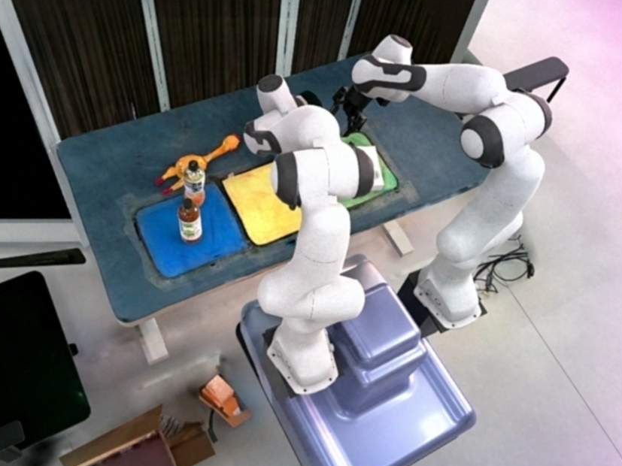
<question>How far does the camera sit from the open carton at pixel (83, 459)? Answer in centimetres. Round it.</question>
<answer>191 centimeters</answer>
<question>How far does the camera sit from the orange carton at pixel (229, 409)? Answer in centimetres. Round it.</question>
<answer>220 centimeters</answer>
<question>How far does the camera sit from the point at (362, 51)? Answer in centimetres. Round it.</question>
<answer>272 centimeters</answer>
<question>How far does the camera sit from the orange rubber chicken at pixel (235, 139)? Answer in centimetres. Round it.</question>
<answer>194 centimeters</answer>
<question>How far does the camera sit from the brown bottle at pixel (187, 220)? Answer in centimetres. Round it.</question>
<answer>164 centimeters</answer>
<question>How far does the camera sit from the point at (494, 110)? Answer in centimetres. Round it.</question>
<answer>124 centimeters</answer>
